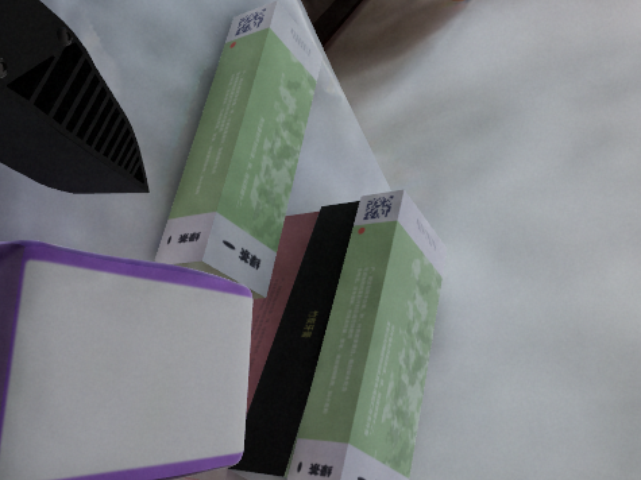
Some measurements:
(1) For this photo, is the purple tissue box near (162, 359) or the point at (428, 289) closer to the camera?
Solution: the purple tissue box near (162, 359)
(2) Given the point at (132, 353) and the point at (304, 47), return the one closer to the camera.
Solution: the point at (132, 353)
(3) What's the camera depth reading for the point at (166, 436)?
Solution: 18.4 centimetres
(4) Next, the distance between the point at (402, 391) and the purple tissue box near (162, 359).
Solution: 18.6 centimetres
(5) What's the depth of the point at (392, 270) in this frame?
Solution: 34.0 centimetres
